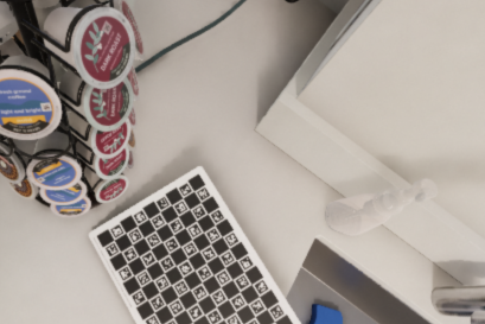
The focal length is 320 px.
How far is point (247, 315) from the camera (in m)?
0.449
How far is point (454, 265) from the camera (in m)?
0.590
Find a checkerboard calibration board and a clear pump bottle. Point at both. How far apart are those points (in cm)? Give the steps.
Checkerboard calibration board: pixel (165, 261), depth ≈ 46.3 cm
Clear pump bottle: pixel (370, 209), depth ≈ 50.3 cm
Difference across the image ≈ 32.9 cm
Depth difference = 50.3 − 46.3 = 4.0 cm
Total distance = √(difference across the image² + depth difference²) = √(32.9² + 4.0²) = 33.1 cm
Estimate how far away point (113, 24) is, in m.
0.205
